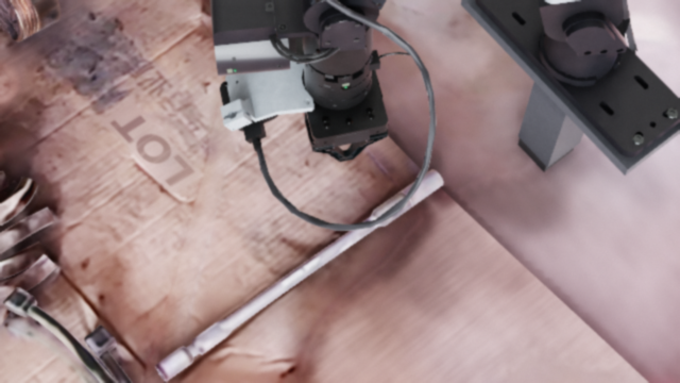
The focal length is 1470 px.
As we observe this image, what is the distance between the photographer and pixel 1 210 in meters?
1.337

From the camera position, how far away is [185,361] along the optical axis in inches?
50.61

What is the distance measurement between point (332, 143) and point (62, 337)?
0.961ft

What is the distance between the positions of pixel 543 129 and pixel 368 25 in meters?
0.320

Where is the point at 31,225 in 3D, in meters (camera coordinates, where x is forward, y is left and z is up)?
(1.341, 0.281, -0.030)

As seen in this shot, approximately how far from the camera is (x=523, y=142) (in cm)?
140.4

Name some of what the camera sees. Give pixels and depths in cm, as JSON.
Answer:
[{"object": "grey socket extension bar", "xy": [228, 325], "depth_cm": 130.2}]

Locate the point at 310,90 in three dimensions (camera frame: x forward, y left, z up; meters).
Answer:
(1.231, 0.024, 0.084)

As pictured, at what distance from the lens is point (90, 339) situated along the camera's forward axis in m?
1.280

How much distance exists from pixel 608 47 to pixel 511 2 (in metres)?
0.130

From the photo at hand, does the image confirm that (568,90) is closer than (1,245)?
Yes

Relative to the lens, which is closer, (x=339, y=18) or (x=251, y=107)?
(x=339, y=18)

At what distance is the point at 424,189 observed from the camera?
53.78 inches

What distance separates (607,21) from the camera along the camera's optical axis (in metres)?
1.131

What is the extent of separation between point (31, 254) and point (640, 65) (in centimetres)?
56.2

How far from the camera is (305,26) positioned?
1.128 m

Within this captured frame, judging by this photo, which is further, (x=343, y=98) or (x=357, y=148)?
(x=357, y=148)

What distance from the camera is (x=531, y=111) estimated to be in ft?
4.416
